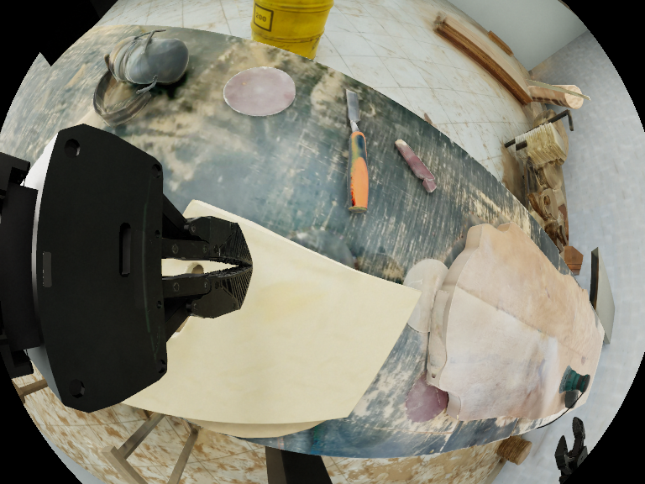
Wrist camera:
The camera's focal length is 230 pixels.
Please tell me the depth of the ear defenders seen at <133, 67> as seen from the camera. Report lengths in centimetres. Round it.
Roughly 22 centimetres
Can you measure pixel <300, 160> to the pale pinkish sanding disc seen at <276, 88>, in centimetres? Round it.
Roughly 15 centimetres
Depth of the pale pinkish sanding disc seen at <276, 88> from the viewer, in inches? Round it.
Roughly 13 inches
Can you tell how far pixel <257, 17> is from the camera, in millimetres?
Roughly 1067 millimetres
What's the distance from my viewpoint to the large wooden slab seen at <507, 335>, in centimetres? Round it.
Roughly 36 centimetres
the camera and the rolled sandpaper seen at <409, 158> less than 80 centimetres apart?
Yes
